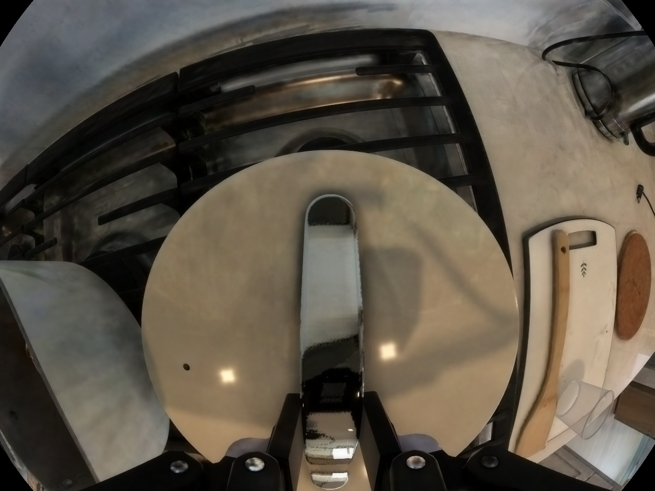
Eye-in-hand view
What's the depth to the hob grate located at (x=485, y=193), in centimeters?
about 17.6 centimeters
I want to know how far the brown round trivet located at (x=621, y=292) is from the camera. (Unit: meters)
about 0.215 meters
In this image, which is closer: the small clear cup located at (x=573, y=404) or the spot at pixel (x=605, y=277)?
the small clear cup located at (x=573, y=404)
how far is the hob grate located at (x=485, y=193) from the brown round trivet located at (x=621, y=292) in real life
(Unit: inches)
about 13.7 inches
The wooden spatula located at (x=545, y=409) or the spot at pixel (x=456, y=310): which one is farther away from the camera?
the wooden spatula located at (x=545, y=409)
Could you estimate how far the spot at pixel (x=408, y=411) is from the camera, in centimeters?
about 10.7 centimeters
